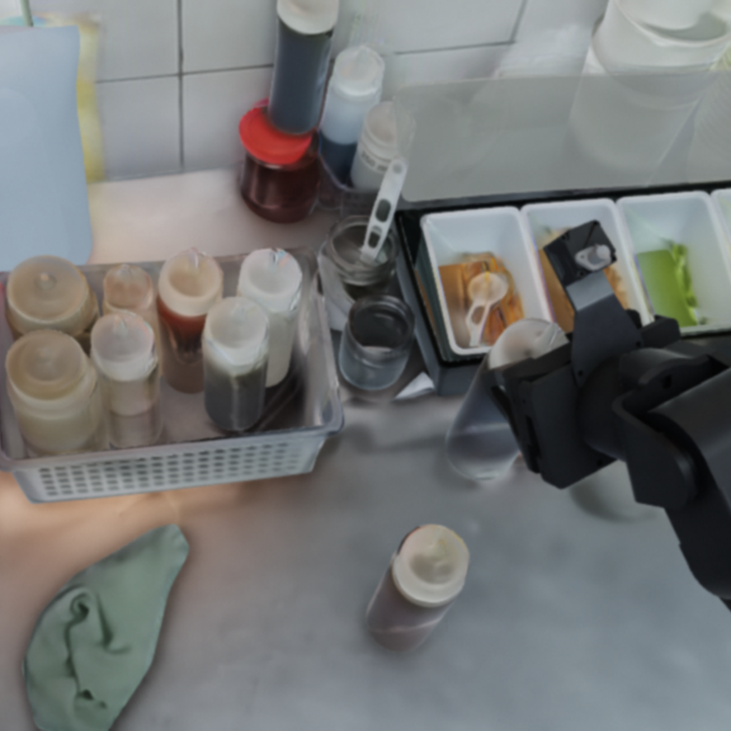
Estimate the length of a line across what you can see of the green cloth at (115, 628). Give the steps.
Real size ≈ 8.9 cm
Edges: (45, 606), (156, 642)
Size in the image = √((156 − 45)² + (642 − 606)²) = 117 px
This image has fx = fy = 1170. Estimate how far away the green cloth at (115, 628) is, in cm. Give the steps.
Depth = focal length × real size / size in the image = 1170 × 8.9 / 117 = 89.0 cm
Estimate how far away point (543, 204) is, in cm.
103.5
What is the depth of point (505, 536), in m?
0.989
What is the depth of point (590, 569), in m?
0.984
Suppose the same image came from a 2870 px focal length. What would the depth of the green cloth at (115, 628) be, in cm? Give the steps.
Depth = focal length × real size / size in the image = 2870 × 8.9 / 117 = 218.3 cm
